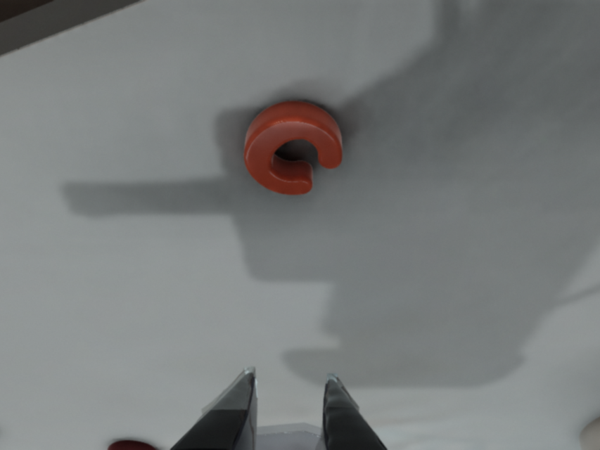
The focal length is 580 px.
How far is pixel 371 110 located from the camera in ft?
0.438

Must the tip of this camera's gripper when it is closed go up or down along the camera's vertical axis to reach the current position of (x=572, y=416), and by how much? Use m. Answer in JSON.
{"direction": "down", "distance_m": 0.042}

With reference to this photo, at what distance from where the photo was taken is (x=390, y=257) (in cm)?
17.0

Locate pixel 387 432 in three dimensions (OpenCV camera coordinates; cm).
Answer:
(3.8, 9.1, 25.0)

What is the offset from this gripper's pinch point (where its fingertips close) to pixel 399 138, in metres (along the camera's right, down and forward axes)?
(0.026, -0.059, 0.004)

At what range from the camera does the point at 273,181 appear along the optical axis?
0.140m

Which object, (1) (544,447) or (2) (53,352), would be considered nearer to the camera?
(2) (53,352)

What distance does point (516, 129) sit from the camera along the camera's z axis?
0.136 m

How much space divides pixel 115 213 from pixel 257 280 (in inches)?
1.83

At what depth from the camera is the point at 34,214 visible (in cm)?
16.1

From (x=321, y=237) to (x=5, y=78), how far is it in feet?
0.286

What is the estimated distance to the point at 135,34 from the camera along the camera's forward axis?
0.122 metres

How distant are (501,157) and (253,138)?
6.2 centimetres

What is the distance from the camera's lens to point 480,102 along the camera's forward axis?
0.131 meters

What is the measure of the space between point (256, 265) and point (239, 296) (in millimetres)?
16

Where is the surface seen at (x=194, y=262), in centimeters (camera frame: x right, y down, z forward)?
(-3.1, 1.1, 17.3)

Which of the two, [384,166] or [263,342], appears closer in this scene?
[384,166]

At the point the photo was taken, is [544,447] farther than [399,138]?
Yes

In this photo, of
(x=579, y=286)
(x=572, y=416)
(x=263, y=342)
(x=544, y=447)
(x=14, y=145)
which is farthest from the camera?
(x=544, y=447)

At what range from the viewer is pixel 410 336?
0.198 m

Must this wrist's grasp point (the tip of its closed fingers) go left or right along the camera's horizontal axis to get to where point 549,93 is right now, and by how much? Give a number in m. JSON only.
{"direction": "right", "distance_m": 0.059}

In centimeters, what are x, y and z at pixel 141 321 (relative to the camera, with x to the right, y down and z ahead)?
(-5.3, 3.2, 19.5)

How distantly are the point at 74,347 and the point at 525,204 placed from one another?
0.159 m

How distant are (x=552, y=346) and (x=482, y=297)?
4.2 cm

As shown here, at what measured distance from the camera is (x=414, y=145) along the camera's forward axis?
0.140 meters

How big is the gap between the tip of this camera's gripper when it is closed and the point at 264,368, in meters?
0.083

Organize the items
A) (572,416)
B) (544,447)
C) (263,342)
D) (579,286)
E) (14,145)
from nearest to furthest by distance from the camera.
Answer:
1. (14,145)
2. (579,286)
3. (263,342)
4. (572,416)
5. (544,447)
